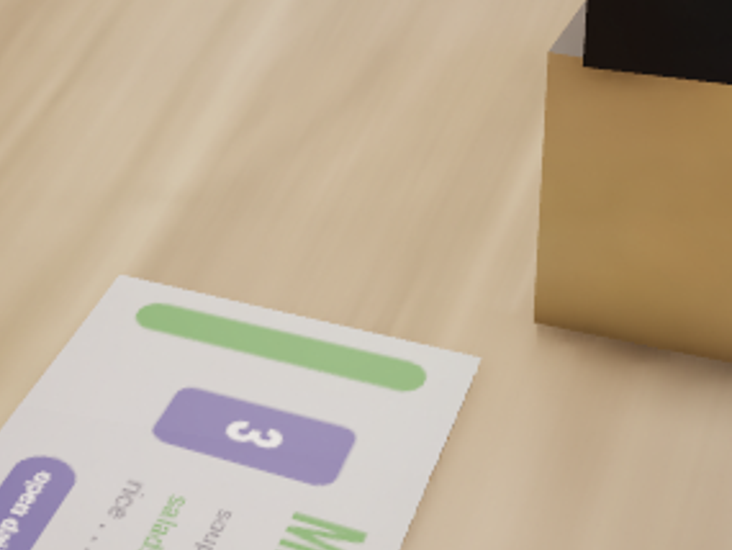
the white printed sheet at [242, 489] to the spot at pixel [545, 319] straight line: 13.8cm
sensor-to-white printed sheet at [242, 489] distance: 92.1cm
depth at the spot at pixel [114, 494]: 91.8cm
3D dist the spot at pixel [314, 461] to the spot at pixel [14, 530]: 9.5cm
